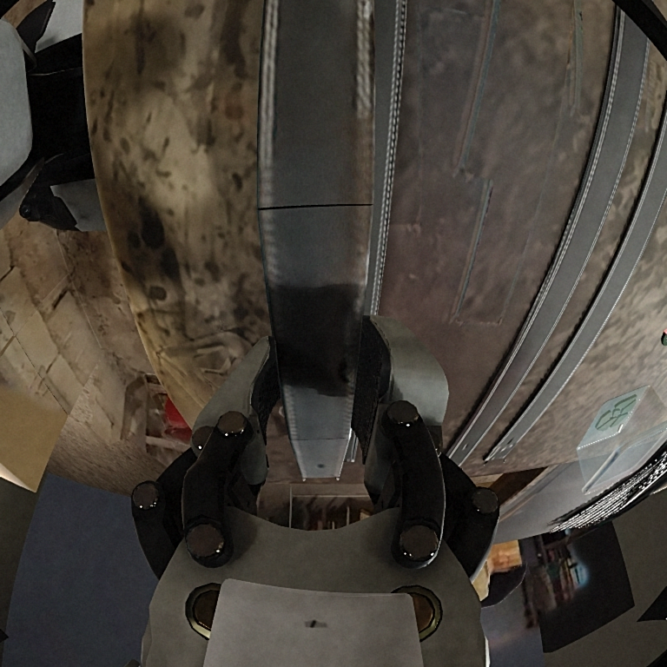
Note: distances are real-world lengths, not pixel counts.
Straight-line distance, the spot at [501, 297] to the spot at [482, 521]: 17.9 cm.
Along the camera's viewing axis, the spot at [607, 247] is 18.0 cm out.
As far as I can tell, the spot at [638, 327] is 23.3 cm from the camera.
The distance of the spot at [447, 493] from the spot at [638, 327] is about 32.0 cm.
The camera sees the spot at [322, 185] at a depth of 8.8 cm.
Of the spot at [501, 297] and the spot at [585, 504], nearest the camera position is the spot at [501, 297].
